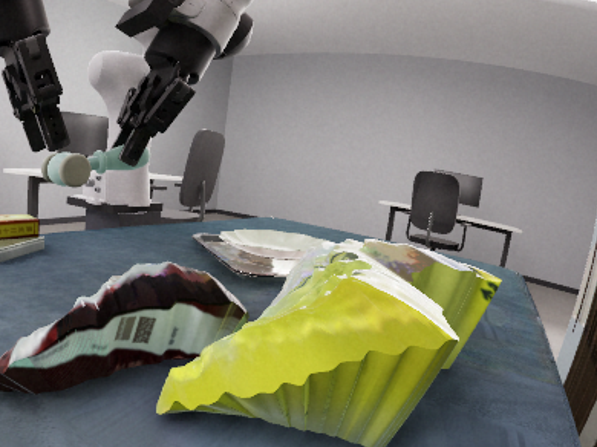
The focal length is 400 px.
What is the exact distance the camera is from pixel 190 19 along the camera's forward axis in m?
0.405

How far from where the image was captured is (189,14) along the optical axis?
1.313ft

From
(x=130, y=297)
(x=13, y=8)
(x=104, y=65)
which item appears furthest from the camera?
(x=104, y=65)

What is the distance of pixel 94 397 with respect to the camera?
0.180 m

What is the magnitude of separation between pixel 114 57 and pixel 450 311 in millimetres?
896

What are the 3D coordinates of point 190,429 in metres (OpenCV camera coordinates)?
(-0.051, 0.101, 0.174)

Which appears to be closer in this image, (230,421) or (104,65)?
(230,421)

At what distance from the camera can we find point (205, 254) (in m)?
0.566

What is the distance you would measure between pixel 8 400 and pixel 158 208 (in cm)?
87.5

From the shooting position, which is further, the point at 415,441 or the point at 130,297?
the point at 130,297

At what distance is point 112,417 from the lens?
16.8cm

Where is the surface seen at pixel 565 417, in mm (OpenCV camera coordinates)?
(204, 132, 228)

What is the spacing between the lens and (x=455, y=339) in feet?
0.482

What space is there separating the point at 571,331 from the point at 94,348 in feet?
3.988

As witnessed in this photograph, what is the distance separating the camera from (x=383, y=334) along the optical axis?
159 mm

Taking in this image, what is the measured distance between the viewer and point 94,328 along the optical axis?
191 millimetres

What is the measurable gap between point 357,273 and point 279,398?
75mm
